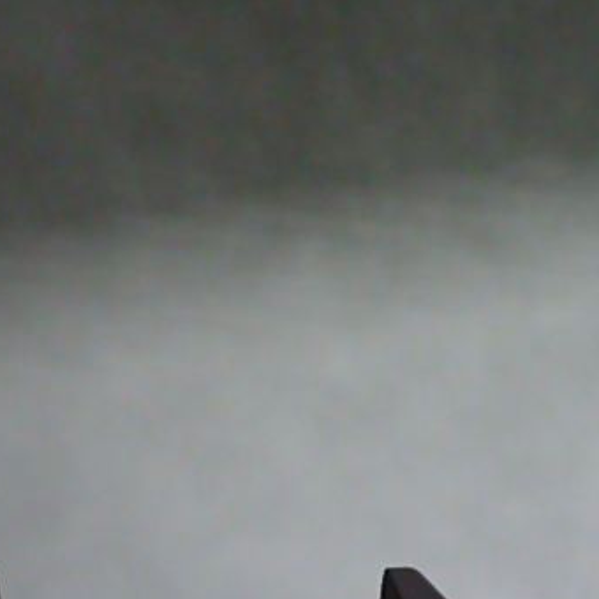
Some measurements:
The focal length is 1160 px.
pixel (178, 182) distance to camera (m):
1.21
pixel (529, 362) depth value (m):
1.11
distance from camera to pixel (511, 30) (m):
1.29
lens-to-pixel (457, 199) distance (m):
1.20
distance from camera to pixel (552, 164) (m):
1.22
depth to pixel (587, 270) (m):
1.16
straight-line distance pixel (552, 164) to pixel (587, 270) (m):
0.12
